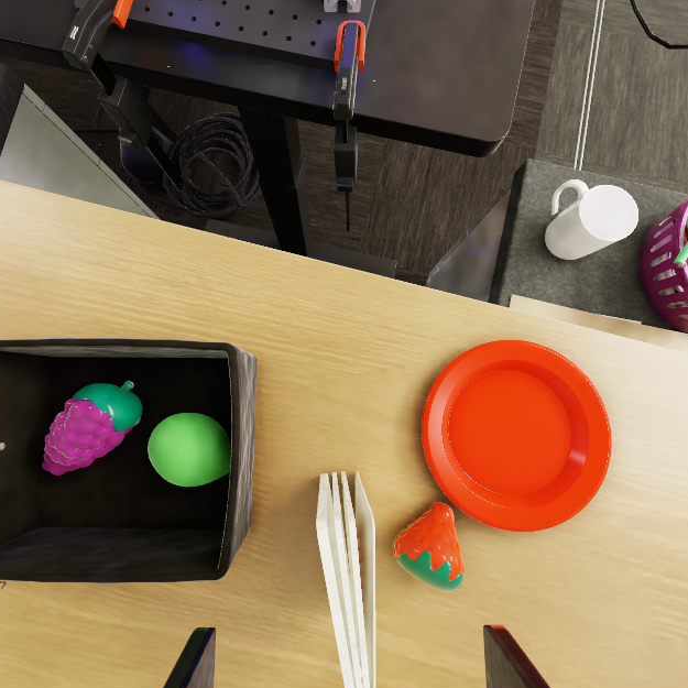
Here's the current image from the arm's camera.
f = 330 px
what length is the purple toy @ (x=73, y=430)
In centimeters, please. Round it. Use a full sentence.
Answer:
The longest side of the purple toy @ (x=73, y=430) is approximately 8 cm.
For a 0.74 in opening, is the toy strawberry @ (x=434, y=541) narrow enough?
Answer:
No
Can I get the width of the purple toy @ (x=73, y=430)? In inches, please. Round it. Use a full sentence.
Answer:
The real width of the purple toy @ (x=73, y=430) is roughly 2 in.
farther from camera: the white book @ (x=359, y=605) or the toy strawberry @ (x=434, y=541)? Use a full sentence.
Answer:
Of the white book @ (x=359, y=605) and the toy strawberry @ (x=434, y=541), the one farther from the camera is the toy strawberry.
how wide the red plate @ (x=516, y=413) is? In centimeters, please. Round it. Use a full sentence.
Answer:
The real width of the red plate @ (x=516, y=413) is about 14 cm.
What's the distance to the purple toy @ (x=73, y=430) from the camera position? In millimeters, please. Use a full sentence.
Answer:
From the viewpoint of this photo, the purple toy @ (x=73, y=430) is 215 mm away.
